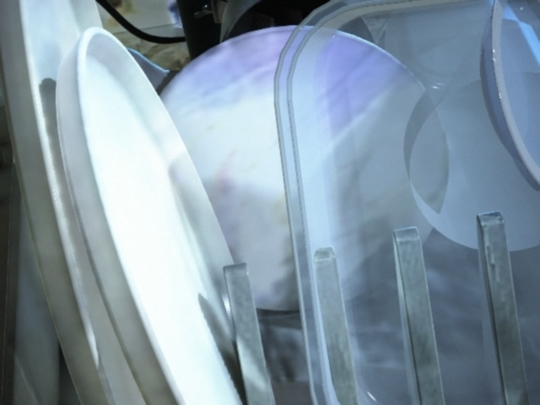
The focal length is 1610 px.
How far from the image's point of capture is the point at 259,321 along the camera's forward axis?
83.4cm

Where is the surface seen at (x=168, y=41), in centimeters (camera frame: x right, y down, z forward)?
(-7.3, -11.5, 115.4)

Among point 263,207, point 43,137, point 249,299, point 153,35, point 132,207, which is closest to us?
point 43,137

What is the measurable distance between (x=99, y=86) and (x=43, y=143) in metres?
0.122

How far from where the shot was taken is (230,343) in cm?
73.6

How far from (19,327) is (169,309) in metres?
0.117

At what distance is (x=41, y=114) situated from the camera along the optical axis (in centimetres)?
54.7

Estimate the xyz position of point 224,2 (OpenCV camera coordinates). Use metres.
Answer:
(-0.028, -0.122, 0.982)

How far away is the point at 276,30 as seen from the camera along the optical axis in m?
0.762

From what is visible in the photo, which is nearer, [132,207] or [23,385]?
[132,207]

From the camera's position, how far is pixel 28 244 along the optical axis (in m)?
0.815

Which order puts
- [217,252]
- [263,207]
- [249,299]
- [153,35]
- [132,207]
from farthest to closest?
1. [153,35]
2. [263,207]
3. [217,252]
4. [249,299]
5. [132,207]

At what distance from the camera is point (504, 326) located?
0.709 meters

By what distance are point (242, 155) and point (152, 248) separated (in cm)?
14.1

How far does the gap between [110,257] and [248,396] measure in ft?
0.589

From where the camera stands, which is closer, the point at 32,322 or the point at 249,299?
the point at 249,299

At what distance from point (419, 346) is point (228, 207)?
142mm

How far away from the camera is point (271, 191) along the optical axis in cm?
80.0

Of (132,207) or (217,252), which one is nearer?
(132,207)

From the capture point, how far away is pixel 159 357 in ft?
1.799

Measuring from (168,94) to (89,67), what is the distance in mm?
121

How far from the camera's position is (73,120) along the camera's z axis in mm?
573

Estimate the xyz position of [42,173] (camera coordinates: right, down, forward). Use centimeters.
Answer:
(-7.7, -1.0, 54.6)
